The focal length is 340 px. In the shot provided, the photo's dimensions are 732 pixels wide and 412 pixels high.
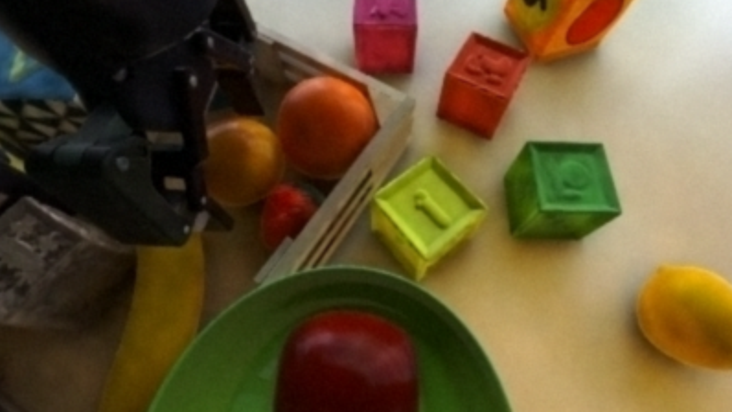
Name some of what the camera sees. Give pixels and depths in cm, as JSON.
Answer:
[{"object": "gray cube", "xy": [59, 256], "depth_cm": 21.1}, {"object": "red cube", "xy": [491, 81], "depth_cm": 25.3}, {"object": "green cube", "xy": [567, 201], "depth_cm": 21.1}, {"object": "yellow-green cube", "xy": [425, 225], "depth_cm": 21.0}, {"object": "yellow lemon", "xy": [679, 308], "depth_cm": 18.8}, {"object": "orange fruit", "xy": [306, 129], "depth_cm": 22.6}]

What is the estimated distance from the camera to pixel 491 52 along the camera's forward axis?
0.266 metres

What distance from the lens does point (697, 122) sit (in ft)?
0.942

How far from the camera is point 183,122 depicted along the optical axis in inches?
6.25

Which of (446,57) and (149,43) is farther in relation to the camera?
(446,57)

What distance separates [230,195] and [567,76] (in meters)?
0.323

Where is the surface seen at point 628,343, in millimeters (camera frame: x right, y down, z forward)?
(181, 93, 221)

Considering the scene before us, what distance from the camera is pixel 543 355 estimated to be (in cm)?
22.2

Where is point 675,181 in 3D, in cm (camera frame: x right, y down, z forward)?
(26.5, -2.1, 26.5)

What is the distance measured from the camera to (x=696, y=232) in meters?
0.247

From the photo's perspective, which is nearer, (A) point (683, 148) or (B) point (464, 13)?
(A) point (683, 148)

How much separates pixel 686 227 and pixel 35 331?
0.470 m

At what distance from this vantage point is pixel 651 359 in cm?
21.6

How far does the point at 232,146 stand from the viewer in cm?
22.3

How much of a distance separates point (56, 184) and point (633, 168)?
36.7 centimetres

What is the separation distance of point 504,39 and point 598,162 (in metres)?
0.188

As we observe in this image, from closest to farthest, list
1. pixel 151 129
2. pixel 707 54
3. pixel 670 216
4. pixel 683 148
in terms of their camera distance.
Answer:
pixel 151 129, pixel 670 216, pixel 683 148, pixel 707 54

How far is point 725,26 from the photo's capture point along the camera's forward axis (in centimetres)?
33.4
